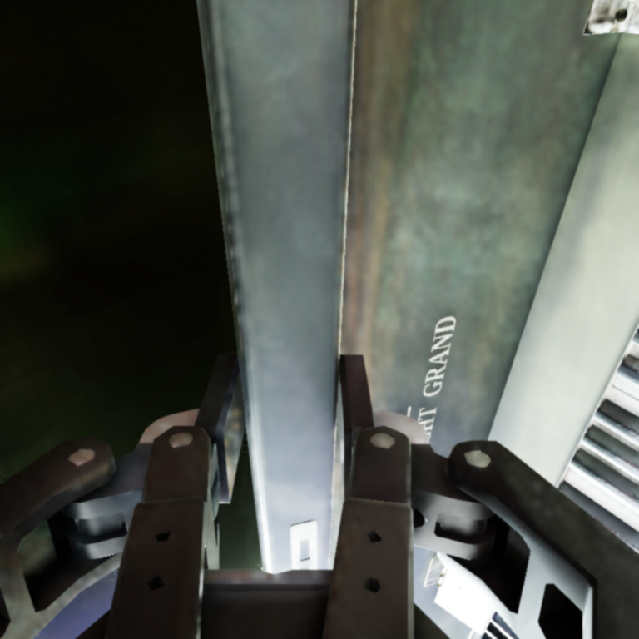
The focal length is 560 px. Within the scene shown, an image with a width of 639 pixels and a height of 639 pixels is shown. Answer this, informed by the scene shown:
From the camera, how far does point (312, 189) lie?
108mm

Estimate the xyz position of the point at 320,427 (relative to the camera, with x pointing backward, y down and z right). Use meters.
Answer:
(-0.156, 0.030, 0.000)

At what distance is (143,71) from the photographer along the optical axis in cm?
20.3

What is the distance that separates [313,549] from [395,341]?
0.083 m

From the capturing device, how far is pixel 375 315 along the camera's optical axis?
204 millimetres

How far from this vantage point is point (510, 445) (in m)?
0.282

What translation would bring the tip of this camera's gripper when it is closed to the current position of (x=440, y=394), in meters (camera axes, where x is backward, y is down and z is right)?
(-0.092, 0.016, 0.063)

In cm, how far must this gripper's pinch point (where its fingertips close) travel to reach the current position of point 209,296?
13.3

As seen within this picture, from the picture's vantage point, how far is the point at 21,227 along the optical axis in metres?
0.198

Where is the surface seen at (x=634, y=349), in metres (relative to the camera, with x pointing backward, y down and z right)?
(-0.339, 0.018, 0.192)

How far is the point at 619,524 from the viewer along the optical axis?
1.334ft

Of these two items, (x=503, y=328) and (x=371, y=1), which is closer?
(x=371, y=1)

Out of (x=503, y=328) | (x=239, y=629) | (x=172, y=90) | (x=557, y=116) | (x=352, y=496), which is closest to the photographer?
(x=239, y=629)

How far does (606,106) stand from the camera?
0.177m

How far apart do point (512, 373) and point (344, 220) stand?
0.171 metres

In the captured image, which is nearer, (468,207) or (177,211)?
(468,207)

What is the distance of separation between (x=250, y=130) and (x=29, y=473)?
0.250ft

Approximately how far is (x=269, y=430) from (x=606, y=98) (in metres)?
0.147

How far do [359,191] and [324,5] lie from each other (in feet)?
0.254

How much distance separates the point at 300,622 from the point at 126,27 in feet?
0.635

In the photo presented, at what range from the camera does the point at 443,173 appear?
0.178 metres

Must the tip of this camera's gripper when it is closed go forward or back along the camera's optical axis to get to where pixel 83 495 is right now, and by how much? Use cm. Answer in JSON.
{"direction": "back", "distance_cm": 5.6}

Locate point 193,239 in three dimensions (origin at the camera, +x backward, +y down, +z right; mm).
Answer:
(-257, -37, -58)

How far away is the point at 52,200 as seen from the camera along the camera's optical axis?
20.1 centimetres

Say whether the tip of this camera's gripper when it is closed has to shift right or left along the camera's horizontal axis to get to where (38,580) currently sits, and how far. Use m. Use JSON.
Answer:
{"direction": "left", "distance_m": 0.047}

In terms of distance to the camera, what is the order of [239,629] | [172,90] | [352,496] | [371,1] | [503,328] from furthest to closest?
[503,328] → [172,90] → [371,1] → [352,496] → [239,629]
